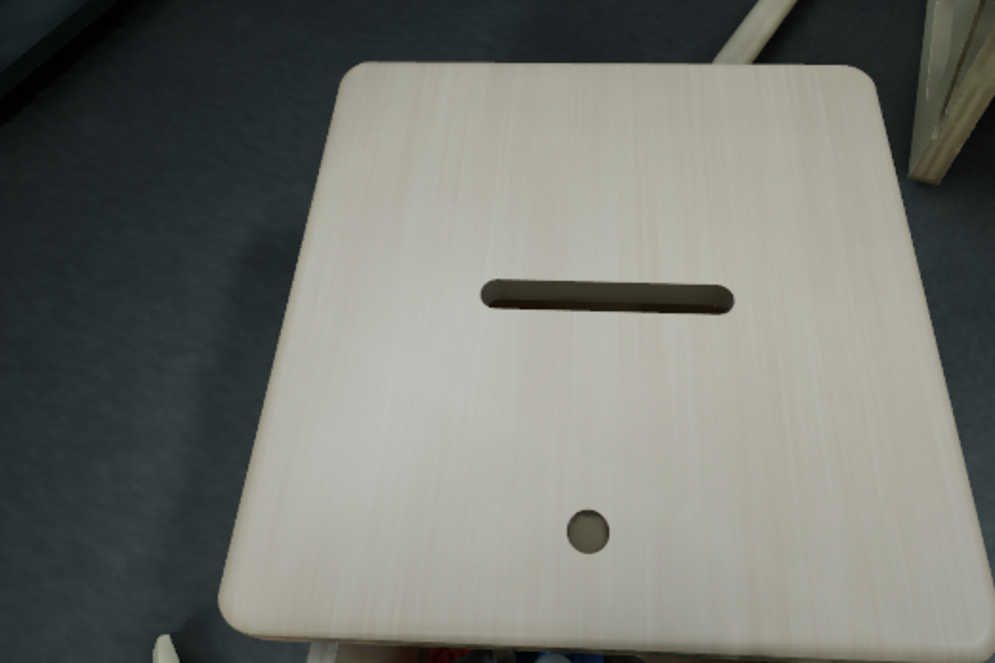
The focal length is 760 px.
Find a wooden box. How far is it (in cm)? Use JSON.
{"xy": [705, 377], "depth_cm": 16.5}
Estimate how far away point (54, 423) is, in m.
0.278
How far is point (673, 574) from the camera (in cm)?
14.5
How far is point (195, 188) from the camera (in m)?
0.332
